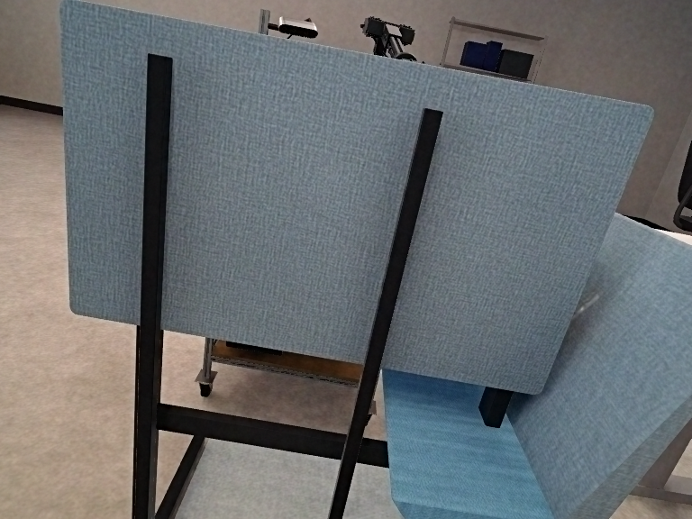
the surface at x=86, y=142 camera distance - 53.9 centimeters
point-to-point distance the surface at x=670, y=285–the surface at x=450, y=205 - 28.3 centimeters
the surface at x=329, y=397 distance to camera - 141.5 centimeters
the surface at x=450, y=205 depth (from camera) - 55.3 centimeters
